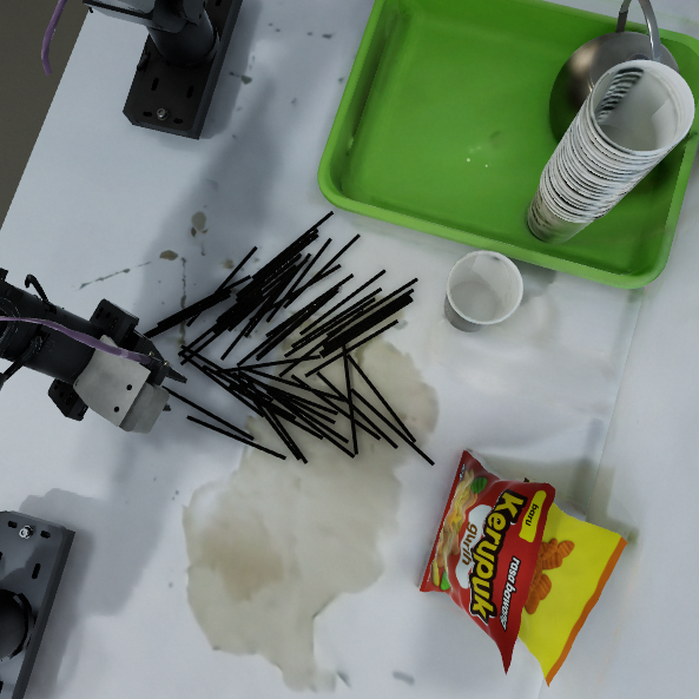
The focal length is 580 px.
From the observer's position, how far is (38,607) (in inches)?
21.81

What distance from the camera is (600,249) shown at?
24.66 inches

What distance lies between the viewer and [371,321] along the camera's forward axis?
0.625m

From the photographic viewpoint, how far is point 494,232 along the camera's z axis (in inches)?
24.96

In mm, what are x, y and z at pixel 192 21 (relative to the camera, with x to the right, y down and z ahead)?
(-149, -312, 553)

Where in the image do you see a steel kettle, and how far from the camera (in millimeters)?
[568,98], 581 millimeters

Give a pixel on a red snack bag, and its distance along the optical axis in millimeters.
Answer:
(473,528), 518 millimeters

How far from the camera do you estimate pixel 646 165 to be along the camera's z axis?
1.422 ft

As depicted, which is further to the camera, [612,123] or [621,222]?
[621,222]

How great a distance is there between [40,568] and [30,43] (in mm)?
1507

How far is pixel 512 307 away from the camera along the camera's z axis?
0.546 metres

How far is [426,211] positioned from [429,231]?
53 millimetres

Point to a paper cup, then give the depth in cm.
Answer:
(482, 295), 62.2 cm

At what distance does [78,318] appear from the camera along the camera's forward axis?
49.6 cm

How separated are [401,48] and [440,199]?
186 mm

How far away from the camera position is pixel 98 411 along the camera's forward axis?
47.0cm

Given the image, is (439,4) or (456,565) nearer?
(456,565)

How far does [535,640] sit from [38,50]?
175.3cm

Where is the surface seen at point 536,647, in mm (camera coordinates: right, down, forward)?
(156, 248, 489)

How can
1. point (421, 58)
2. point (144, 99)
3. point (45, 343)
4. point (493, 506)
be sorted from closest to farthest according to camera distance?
1. point (45, 343)
2. point (493, 506)
3. point (144, 99)
4. point (421, 58)
